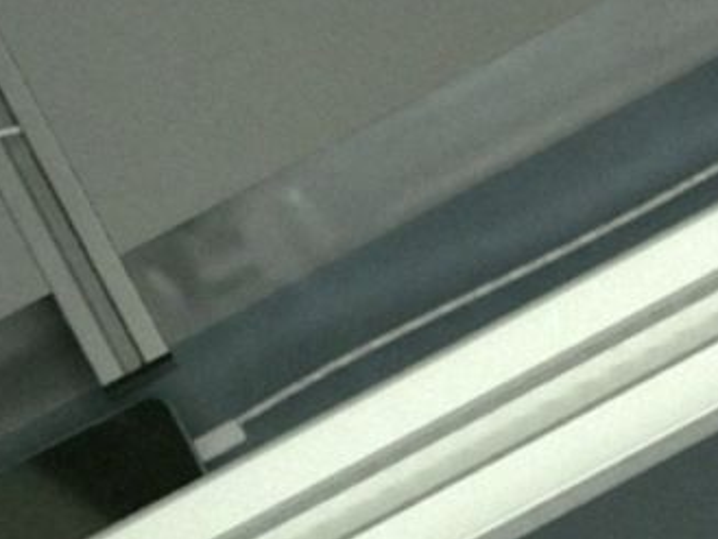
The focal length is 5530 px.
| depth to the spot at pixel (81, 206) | 7.1 ft. |
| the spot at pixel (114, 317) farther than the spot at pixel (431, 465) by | 3.2 ft. |
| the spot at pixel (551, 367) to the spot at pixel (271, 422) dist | 3.3 ft. |
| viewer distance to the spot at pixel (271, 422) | 7.2 ft. |
